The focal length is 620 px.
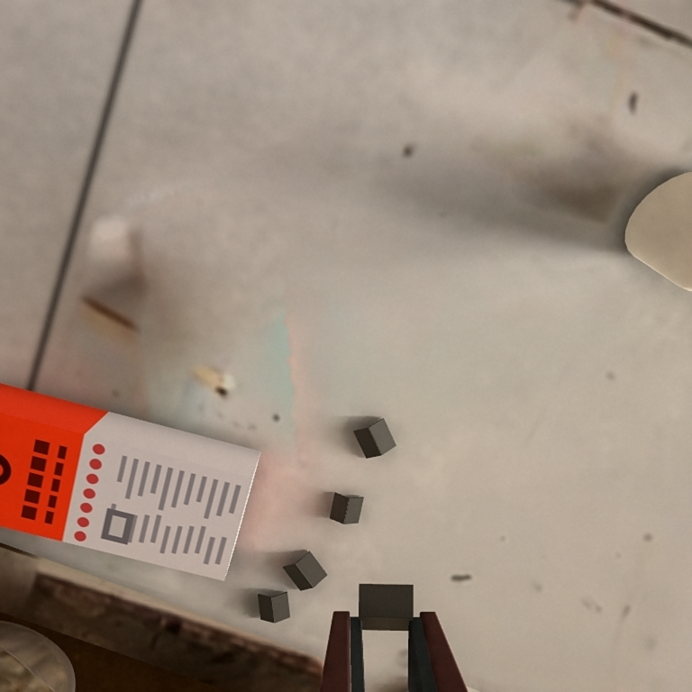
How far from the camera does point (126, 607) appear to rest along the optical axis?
23.2cm

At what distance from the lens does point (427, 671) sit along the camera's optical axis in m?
0.139

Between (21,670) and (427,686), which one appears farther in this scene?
(21,670)

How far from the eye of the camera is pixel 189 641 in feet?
0.767

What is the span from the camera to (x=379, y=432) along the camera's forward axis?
8.65 inches

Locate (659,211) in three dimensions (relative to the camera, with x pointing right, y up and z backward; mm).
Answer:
(98, 42, -194)

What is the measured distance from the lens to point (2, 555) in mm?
227

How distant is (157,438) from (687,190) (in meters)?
0.187

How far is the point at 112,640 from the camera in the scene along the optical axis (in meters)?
0.229

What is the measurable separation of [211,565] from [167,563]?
1.5cm

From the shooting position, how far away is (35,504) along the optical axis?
0.665ft

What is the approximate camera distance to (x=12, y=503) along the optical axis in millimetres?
203

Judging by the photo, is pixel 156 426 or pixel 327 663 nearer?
pixel 327 663

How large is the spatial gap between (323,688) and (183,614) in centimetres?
12.1

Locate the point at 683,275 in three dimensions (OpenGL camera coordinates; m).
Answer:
(0.099, 0.021, -0.183)

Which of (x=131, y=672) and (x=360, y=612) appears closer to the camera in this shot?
(x=360, y=612)
